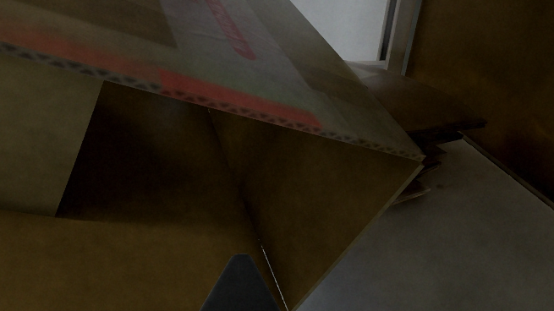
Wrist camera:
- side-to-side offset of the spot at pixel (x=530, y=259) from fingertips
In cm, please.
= right: 24.1
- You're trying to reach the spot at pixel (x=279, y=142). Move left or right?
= right
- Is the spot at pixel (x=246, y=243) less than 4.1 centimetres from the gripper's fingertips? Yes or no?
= No
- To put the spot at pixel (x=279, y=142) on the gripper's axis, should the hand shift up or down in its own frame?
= down
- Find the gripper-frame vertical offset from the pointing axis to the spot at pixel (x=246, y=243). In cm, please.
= down: 5.0
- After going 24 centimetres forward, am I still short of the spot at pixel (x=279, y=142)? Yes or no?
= No
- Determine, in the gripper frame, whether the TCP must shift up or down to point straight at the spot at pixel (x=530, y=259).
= down
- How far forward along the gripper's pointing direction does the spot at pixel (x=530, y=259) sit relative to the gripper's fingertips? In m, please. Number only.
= 0.207
